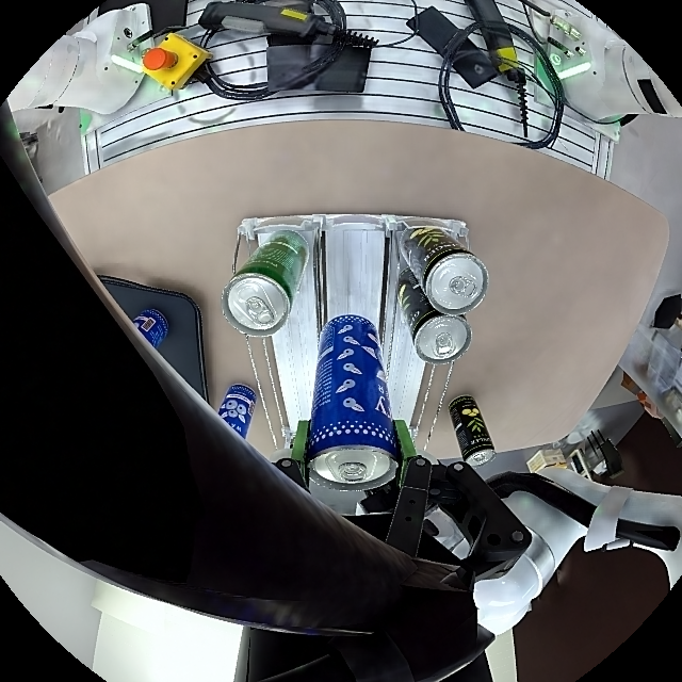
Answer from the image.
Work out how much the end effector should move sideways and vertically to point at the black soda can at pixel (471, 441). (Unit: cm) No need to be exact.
In the plane perpendicular to the gripper's axis, the tool must move to align with the black soda can at pixel (471, 441) by 19 centimetres to the right and 15 centimetres down.
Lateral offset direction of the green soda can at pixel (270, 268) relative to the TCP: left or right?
Relative to my fingers, the green soda can at pixel (270, 268) is on my left.
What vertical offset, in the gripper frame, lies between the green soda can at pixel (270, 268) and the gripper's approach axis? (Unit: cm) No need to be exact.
From the hand camera's perspective, the green soda can at pixel (270, 268) is offset from the gripper centerline by 10 centimetres up.
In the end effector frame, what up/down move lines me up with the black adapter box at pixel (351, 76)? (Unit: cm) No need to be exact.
From the hand camera's perspective, the black adapter box at pixel (351, 76) is offset from the gripper centerline by 38 centimetres up.
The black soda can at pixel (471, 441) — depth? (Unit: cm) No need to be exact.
The distance between the lens and the black soda can at pixel (471, 441) is 37 centimetres.
